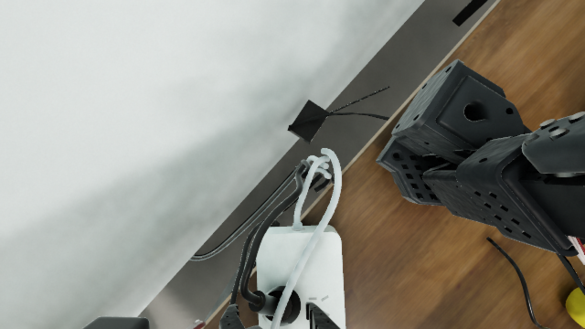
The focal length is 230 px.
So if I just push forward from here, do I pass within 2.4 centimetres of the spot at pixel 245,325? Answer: Nope.
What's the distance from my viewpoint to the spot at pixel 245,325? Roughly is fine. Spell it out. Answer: Twenty-three centimetres.
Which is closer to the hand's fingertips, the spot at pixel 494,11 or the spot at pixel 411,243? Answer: The spot at pixel 411,243.
